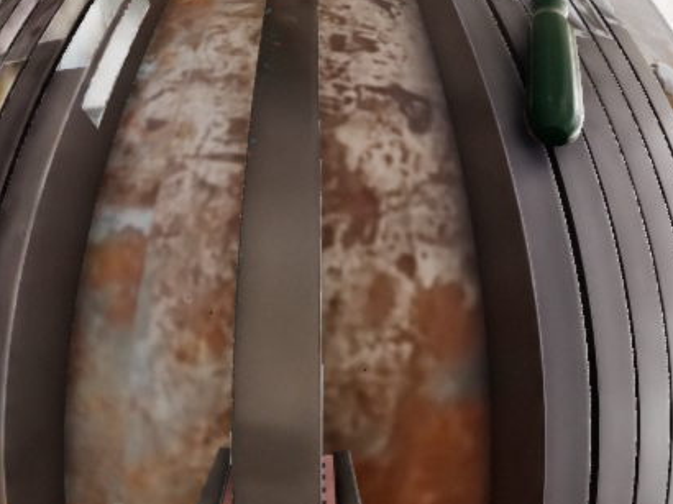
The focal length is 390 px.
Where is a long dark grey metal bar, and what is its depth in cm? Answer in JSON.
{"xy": [276, 192], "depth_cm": 8.9}
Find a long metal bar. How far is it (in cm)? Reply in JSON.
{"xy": [619, 214], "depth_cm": 10.8}
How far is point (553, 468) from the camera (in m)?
0.078
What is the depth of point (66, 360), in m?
0.119
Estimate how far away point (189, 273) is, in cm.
13.7
